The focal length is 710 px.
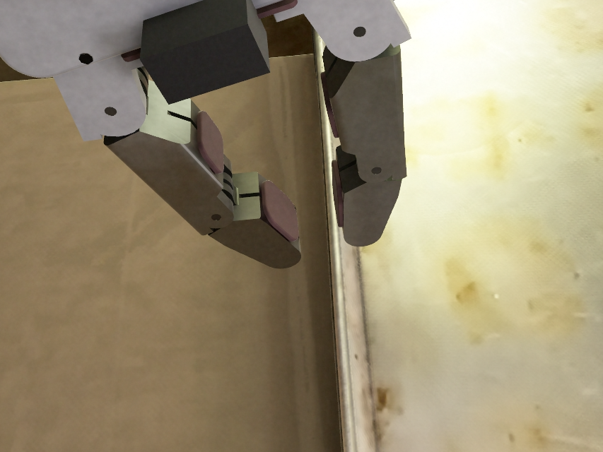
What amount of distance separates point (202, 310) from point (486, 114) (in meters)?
0.249

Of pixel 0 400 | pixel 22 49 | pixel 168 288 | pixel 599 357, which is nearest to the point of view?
pixel 22 49

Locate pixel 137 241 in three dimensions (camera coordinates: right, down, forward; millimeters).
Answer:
(-117, 11, 509)

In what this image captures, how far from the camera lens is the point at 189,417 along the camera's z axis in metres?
0.425

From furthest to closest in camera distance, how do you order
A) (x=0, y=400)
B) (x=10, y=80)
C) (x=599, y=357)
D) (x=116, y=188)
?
(x=10, y=80) → (x=116, y=188) → (x=0, y=400) → (x=599, y=357)

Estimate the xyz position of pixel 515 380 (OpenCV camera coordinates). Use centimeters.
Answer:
(11.9, 8.6, 39.0)

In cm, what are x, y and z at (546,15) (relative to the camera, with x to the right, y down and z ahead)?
(20.3, -17.4, 57.8)

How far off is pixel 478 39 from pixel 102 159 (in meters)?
0.316

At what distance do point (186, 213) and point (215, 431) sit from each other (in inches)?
5.71

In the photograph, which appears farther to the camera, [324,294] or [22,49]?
[324,294]

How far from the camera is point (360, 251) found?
0.452m

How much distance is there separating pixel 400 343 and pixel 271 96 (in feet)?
0.884

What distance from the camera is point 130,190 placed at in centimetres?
54.0

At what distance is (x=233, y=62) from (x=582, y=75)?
374mm

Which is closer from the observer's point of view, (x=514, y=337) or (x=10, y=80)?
(x=514, y=337)

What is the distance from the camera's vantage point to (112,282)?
0.489m

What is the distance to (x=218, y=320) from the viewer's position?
464mm

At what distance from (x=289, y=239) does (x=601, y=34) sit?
1.133 ft

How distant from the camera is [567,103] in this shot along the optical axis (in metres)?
0.517

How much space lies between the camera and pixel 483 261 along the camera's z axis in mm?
440

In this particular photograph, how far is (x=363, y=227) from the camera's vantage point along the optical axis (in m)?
0.372

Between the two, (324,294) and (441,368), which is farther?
(324,294)

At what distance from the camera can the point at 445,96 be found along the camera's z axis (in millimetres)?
533
